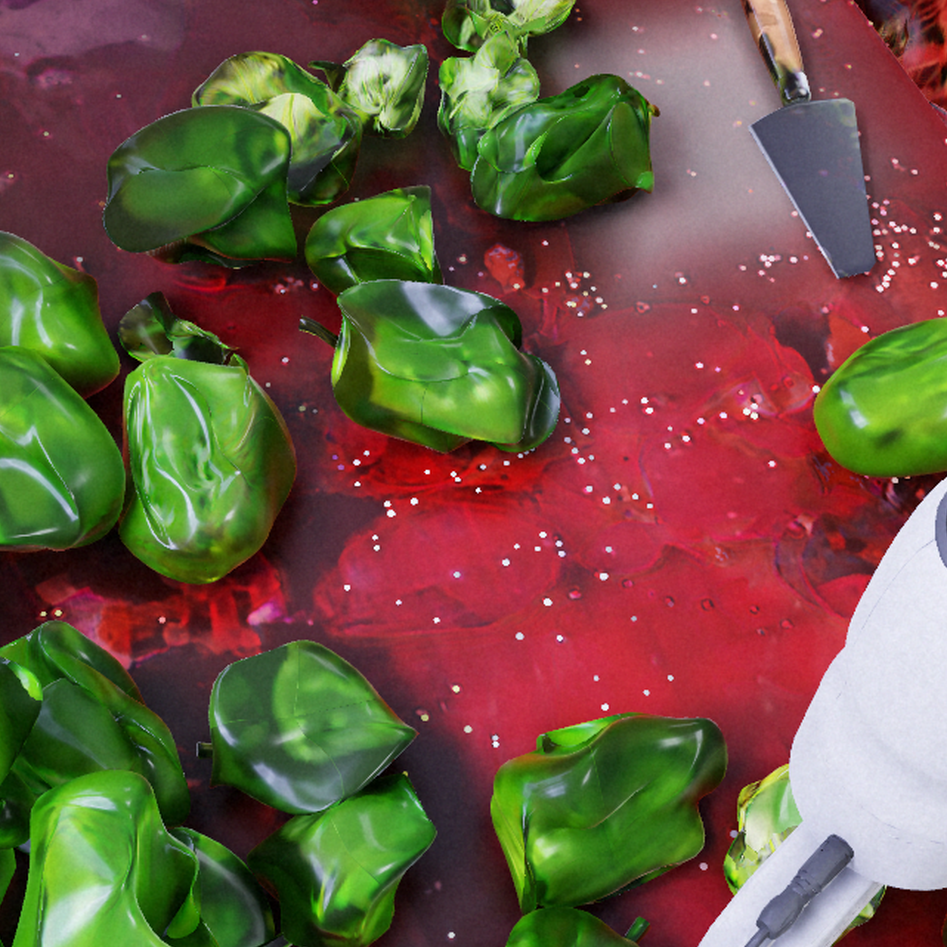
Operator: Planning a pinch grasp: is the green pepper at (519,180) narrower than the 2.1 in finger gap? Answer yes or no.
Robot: No.
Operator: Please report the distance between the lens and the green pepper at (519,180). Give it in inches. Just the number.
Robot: 28.1
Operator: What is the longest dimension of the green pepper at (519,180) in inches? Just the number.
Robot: 4.4
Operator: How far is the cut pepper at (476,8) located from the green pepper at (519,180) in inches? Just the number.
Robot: 6.4
